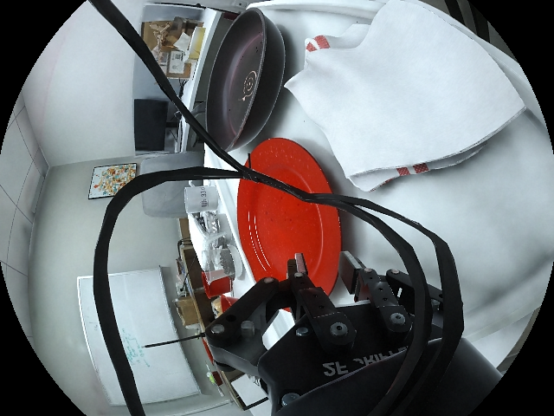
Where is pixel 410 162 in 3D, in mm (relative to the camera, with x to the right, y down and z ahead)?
(96, -33, 114)

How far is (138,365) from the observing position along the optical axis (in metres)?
0.927

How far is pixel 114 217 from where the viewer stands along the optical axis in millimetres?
54

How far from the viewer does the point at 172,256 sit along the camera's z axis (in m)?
1.627

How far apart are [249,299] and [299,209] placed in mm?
172

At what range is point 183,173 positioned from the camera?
78mm

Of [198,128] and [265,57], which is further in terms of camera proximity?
[265,57]

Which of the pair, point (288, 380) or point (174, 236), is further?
point (174, 236)

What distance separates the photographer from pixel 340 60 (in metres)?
0.124

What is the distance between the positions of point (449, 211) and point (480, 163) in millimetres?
45

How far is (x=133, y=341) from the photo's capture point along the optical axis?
3.394 feet

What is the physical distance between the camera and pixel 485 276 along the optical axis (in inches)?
3.04

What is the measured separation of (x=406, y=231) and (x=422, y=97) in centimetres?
10.9

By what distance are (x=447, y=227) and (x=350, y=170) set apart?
0.326 ft

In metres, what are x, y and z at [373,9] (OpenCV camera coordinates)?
(0.088, -0.181, 0.094)

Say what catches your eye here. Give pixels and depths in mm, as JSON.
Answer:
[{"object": "white cloth", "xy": [376, 123], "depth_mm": 133}, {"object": "clear cup", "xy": [221, 267], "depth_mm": 435}, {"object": "frying pan", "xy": [254, 47], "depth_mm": 314}]

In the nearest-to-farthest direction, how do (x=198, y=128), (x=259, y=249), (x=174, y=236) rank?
(x=198, y=128) < (x=259, y=249) < (x=174, y=236)

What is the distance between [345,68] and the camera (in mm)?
125
